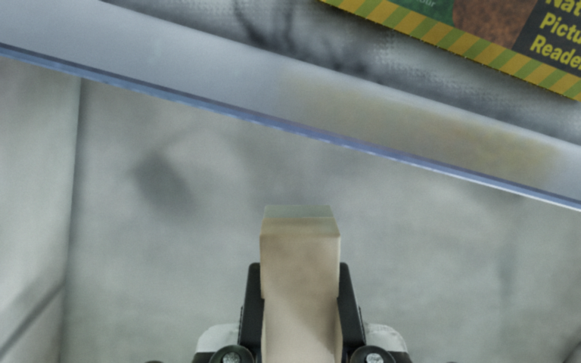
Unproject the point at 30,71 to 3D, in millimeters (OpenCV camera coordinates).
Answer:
(-87, -37, 129)

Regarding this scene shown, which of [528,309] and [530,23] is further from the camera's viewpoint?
[528,309]

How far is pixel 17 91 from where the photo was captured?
0.408ft

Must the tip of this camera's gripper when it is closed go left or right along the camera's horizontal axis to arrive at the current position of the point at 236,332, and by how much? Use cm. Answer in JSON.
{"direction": "left", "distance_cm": 1.9}

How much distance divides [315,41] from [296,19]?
11 millimetres

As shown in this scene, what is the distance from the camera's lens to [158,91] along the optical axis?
0.054 m

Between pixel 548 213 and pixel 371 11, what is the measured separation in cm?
13.8

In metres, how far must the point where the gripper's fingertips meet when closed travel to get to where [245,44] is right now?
0.100

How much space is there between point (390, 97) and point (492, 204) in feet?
0.338

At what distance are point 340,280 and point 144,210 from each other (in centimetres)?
11.1

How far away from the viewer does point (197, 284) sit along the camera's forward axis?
211 mm

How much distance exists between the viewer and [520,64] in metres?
0.155

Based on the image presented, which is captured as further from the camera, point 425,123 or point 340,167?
point 340,167

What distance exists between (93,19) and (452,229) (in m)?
0.180

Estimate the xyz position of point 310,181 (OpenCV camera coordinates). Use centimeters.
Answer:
(1.0, 0.0, 18.6)

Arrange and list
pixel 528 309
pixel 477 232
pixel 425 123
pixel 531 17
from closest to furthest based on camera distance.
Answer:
pixel 425 123 → pixel 531 17 → pixel 477 232 → pixel 528 309

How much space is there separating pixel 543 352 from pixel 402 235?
5.14 inches

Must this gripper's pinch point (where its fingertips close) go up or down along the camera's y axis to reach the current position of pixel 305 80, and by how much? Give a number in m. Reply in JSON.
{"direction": "up", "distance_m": 0.065}

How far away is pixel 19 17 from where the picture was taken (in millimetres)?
72

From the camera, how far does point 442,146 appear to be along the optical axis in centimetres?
7.2

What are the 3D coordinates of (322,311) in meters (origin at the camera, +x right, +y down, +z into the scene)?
(0.010, 0.042, 0.123)

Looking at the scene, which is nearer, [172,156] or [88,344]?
[172,156]

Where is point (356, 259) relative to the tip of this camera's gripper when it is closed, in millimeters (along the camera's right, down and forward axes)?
(33, 4, 61)

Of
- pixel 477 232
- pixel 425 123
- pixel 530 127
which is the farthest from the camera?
pixel 477 232

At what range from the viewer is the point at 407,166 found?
0.183 metres

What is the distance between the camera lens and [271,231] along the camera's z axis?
118mm

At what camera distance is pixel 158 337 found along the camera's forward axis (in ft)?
0.743
